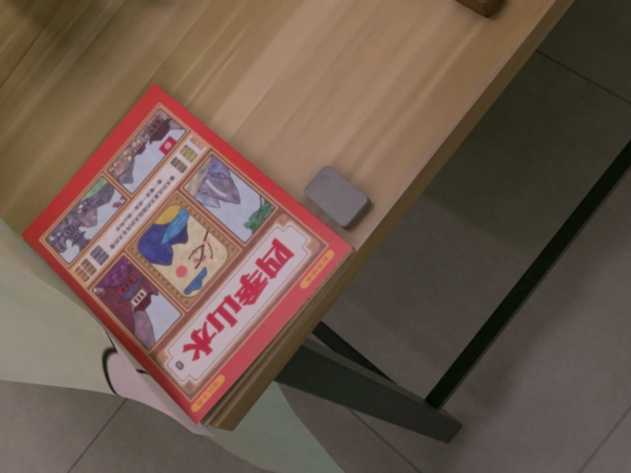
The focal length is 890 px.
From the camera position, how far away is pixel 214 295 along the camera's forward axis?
22.69 inches

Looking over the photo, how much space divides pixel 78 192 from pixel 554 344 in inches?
31.25

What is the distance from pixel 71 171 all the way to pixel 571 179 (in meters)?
0.84

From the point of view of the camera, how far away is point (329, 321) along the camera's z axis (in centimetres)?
134.9

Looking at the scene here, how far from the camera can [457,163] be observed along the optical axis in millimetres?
1352

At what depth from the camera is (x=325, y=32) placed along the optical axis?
616 millimetres

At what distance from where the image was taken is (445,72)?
0.58 meters

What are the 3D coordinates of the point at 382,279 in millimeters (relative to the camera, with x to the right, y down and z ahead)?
(101, 65, 1340)

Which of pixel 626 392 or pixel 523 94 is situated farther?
pixel 523 94

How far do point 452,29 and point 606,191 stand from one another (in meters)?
0.59

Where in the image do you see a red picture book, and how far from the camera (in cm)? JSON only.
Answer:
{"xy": [194, 258], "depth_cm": 59.0}

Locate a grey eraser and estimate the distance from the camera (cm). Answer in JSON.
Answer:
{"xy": [330, 196], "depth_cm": 56.8}

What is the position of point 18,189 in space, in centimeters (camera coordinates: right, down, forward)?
(-22.5, -3.6, 67.0)

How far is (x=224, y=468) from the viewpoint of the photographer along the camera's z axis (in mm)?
1339

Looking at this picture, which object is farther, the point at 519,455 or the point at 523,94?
the point at 523,94

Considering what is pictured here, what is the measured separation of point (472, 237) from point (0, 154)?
2.586 feet

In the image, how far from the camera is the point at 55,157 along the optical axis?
26.24 inches

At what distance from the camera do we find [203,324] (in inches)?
22.51

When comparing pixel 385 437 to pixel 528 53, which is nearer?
pixel 528 53
